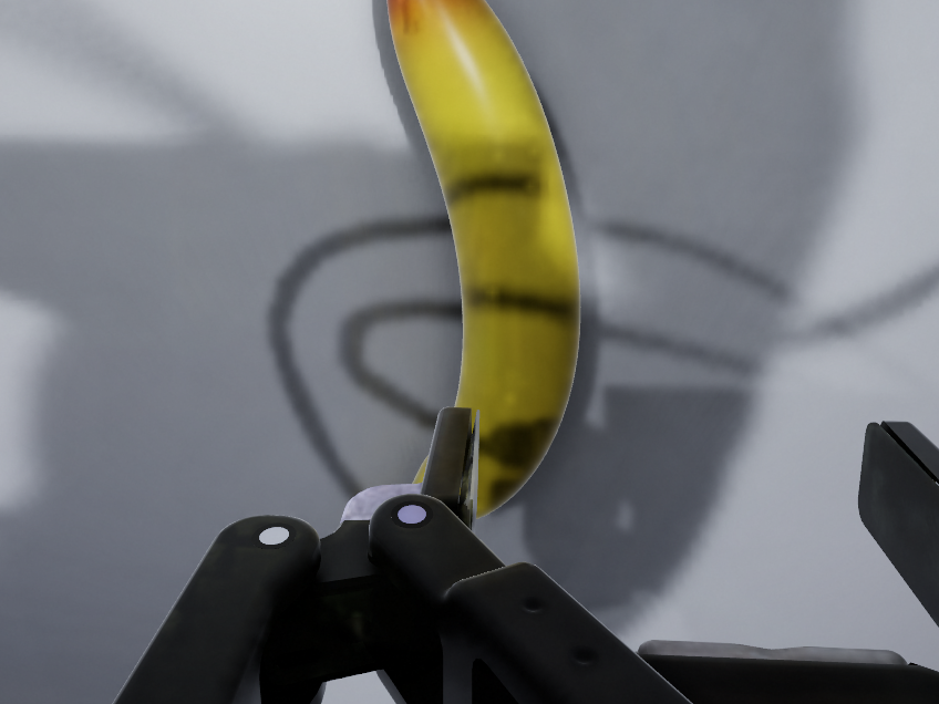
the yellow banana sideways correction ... Left: 33 mm.
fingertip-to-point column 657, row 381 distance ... 126 mm.
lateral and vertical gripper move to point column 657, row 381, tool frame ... Right: 22 mm and down: 37 mm.
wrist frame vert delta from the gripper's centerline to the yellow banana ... Up: 27 mm.
